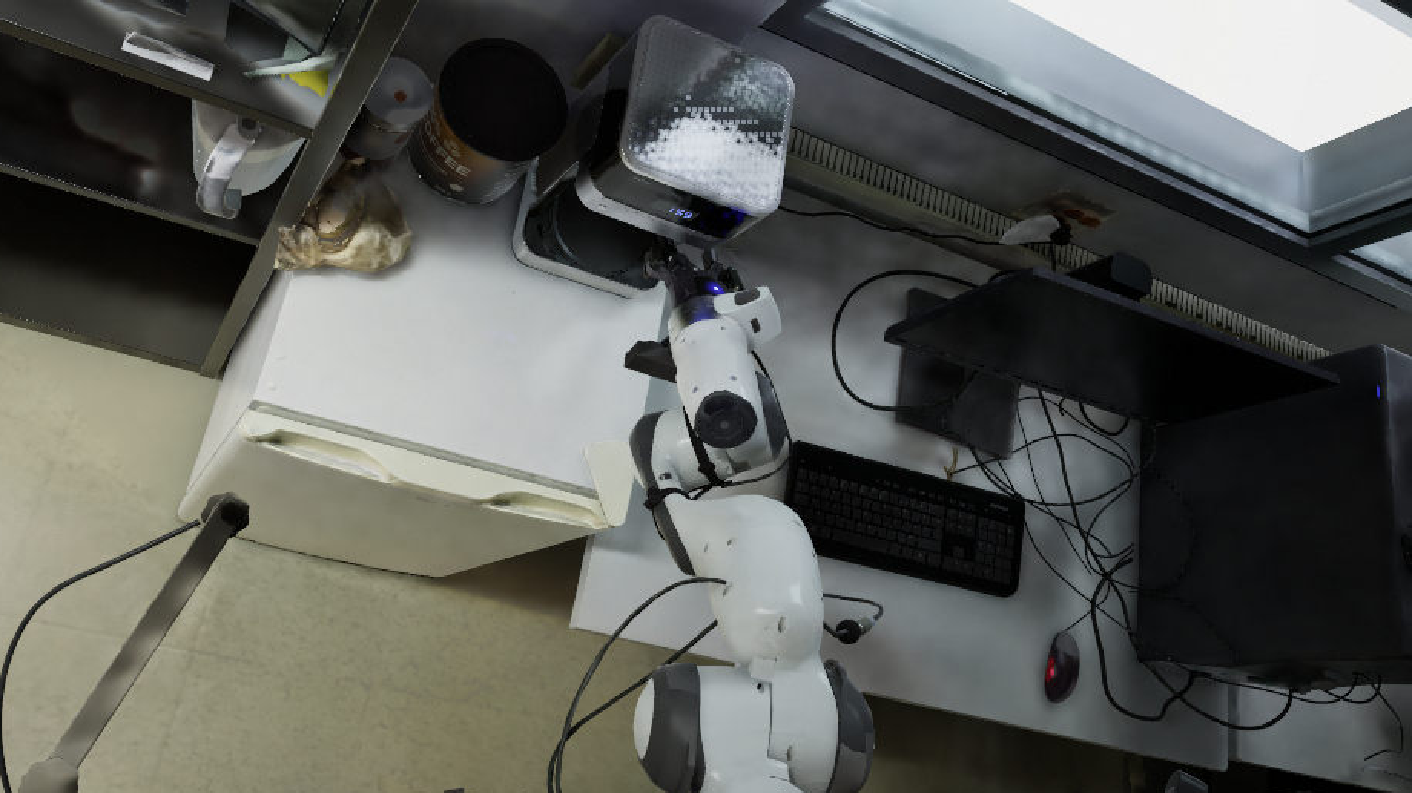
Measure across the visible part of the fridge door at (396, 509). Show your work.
Real size ≈ 47.4 cm
Edges: (210, 461), (541, 548)
Size in the image = √((541 − 210)² + (548 − 461)²) = 342 px
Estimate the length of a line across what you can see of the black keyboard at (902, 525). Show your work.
Real size ≈ 16.4 cm
Edges: (891, 571), (916, 471)
Size in the image = √((916 − 891)² + (571 − 471)²) = 103 px
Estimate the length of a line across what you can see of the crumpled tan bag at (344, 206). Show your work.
Real size ≈ 13.3 cm
Edges: (343, 268), (345, 159)
Size in the image = √((345 − 343)² + (268 − 159)²) = 109 px
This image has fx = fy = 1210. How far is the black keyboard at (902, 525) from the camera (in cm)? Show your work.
Depth = focal length × real size ÷ size in the image = 1210 × 16.4 ÷ 103 = 192.7 cm
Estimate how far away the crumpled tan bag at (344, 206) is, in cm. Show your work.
Depth = focal length × real size ÷ size in the image = 1210 × 13.3 ÷ 109 = 147.6 cm
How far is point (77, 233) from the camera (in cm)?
207.6
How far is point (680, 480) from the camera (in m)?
1.37
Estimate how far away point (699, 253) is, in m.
1.89
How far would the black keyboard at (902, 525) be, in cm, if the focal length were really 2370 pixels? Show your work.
Depth = focal length × real size ÷ size in the image = 2370 × 16.4 ÷ 103 = 377.4 cm
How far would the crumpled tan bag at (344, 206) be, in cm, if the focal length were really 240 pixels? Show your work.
Depth = focal length × real size ÷ size in the image = 240 × 13.3 ÷ 109 = 29.3 cm
